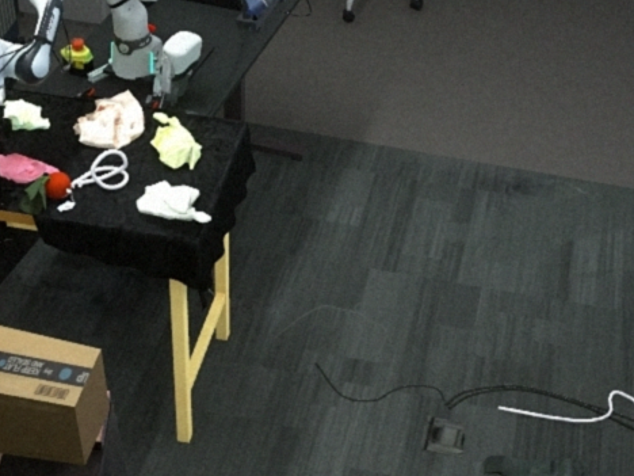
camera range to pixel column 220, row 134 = 12.8 ft.
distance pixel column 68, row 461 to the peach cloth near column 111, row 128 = 3.4 ft.
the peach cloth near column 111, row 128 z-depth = 12.4 ft.
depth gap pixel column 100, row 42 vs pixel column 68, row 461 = 3.9 ft.
